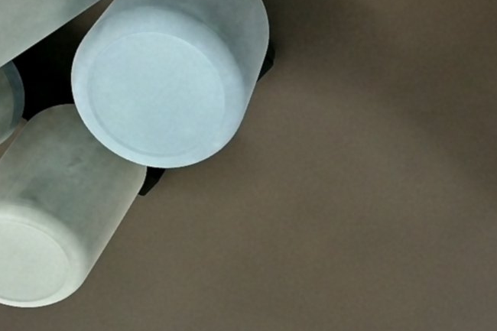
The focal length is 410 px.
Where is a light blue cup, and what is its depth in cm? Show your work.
Position in the image: (175, 45)
Edges: (107, 7), (243, 115)
Apparent span = sqrt((243 - 107)**2 + (115 - 7)**2) = 174 px
Physical span ~ 5.6 cm
Depth = focal length * physical span / apparent span = 410 * 5.6 / 174 = 13.2 cm
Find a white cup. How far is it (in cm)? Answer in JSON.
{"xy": [52, 230], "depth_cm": 16.7}
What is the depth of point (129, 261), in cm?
33.5
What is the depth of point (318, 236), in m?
0.313
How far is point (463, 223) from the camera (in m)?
0.301
